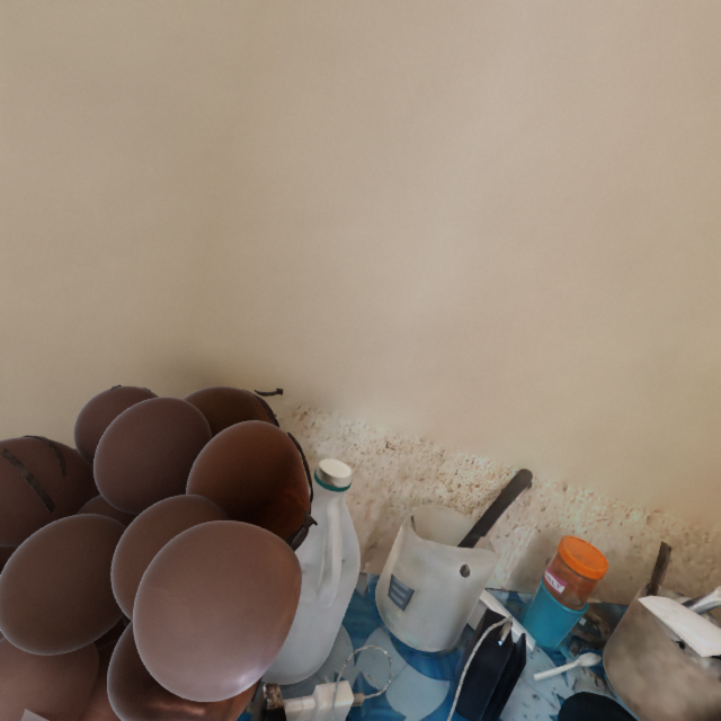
> depth from camera for the spot at (116, 626)
Answer in inches.
17.8 in
> Tell which is farther away: the cut white jug holder at pixel (438, 581) or the jar at pixel (557, 584).
The jar
> Tell me the distance from the camera to the spot at (130, 442). Answer in inches.
14.6 in
